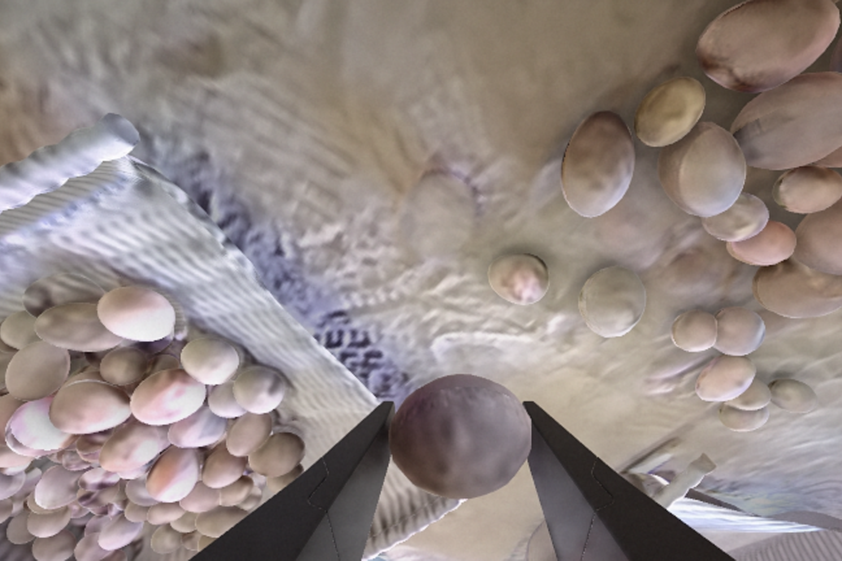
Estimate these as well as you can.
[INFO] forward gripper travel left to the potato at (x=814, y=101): 79 mm.
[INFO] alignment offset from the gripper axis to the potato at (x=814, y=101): 159 mm to the right, 104 mm up.
